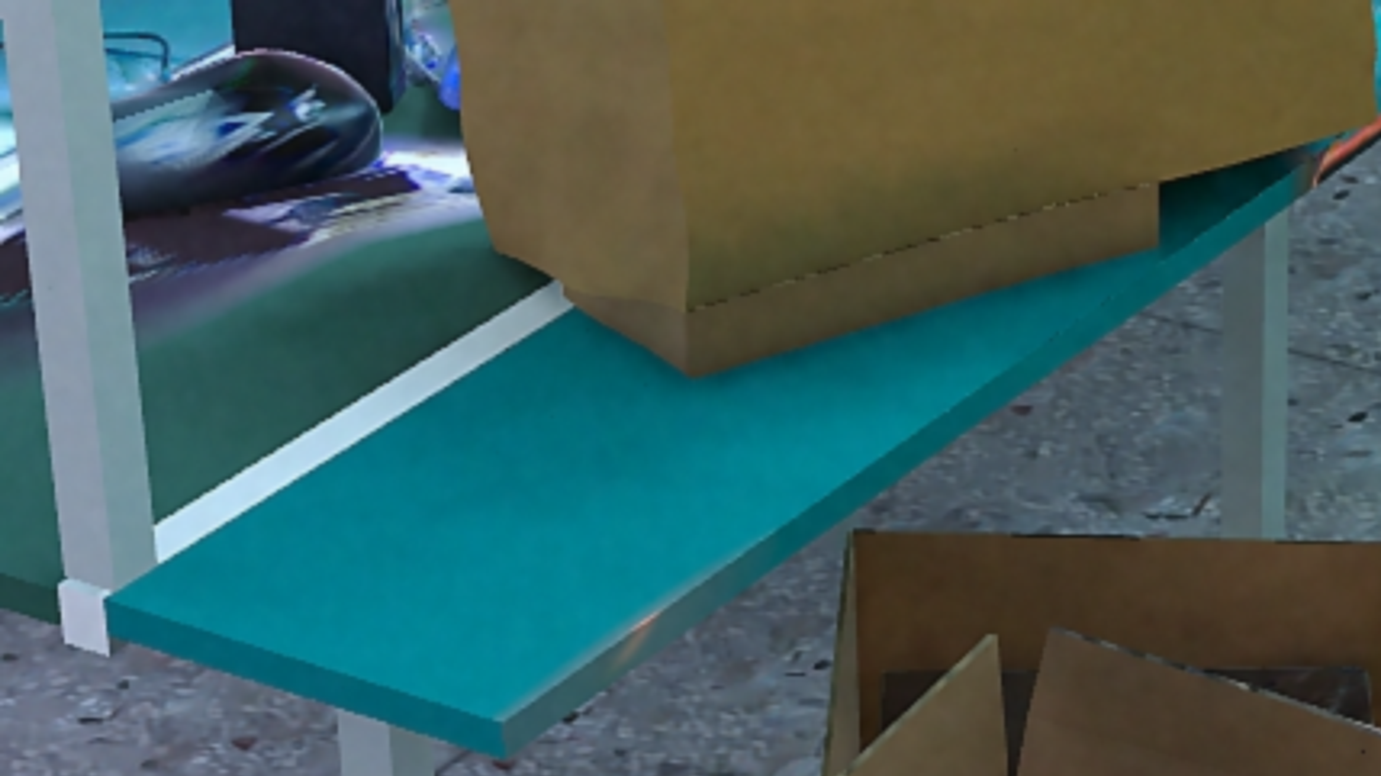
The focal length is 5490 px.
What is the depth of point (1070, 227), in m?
3.705
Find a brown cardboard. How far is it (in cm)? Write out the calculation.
Pixel: (738, 342)
Opposite edges: (621, 332), (1158, 240)
Size in pixels = √((1158 - 621)² + (332 - 240)²) = 545 px
Real size ≈ 38.4 cm
Depth = focal length × real size / size in pixels = 5490 × 38.4 / 545 = 386.8 cm
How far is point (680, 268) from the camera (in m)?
3.542
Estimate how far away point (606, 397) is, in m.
3.558
